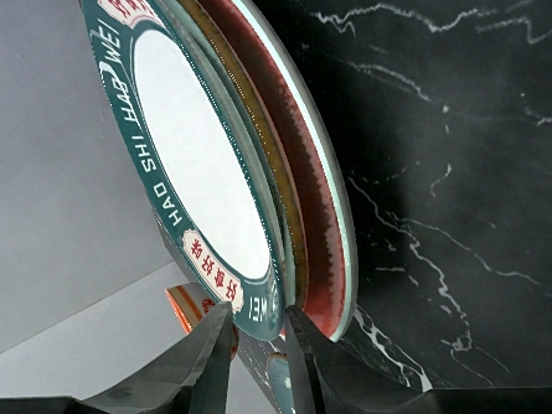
The scene depth at the plate near (196, 187) is 23.7cm.
The camera sees the spot at (548, 128) at a depth of 8.1cm.
Looking through the camera, the spot at (304, 251) is about 12.8cm away.
